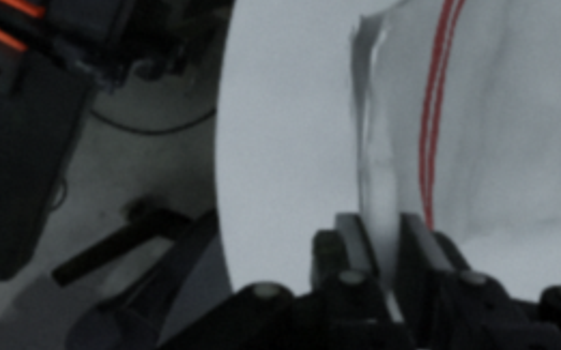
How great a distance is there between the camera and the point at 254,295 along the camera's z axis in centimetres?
11.6

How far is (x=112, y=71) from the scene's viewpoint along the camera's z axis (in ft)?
1.033

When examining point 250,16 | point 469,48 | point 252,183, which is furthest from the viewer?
point 252,183

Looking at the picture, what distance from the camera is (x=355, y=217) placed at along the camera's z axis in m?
0.159

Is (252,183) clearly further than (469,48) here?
Yes

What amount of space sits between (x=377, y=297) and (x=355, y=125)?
0.057 meters

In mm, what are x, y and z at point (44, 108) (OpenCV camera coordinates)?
(-153, -42, 375)

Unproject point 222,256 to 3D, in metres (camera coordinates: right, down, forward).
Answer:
(-0.069, 0.097, 0.683)

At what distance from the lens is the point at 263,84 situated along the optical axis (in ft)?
1.355

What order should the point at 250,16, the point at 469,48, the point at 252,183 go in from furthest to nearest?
the point at 252,183
the point at 250,16
the point at 469,48

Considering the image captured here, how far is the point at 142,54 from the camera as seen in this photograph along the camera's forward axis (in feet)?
1.242

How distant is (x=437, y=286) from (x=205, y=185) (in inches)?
45.30

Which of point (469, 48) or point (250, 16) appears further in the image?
point (250, 16)

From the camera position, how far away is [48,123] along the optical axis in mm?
379

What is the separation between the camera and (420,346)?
138mm

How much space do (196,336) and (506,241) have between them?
0.374 m

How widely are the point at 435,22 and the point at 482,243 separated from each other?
26.9 centimetres

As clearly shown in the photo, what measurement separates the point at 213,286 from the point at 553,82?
41.9 cm

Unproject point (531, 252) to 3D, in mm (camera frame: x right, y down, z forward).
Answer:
(181, 57, 432)

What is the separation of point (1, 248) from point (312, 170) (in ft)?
0.778

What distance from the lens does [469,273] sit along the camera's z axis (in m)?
0.124

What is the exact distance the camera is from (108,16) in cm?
34.9
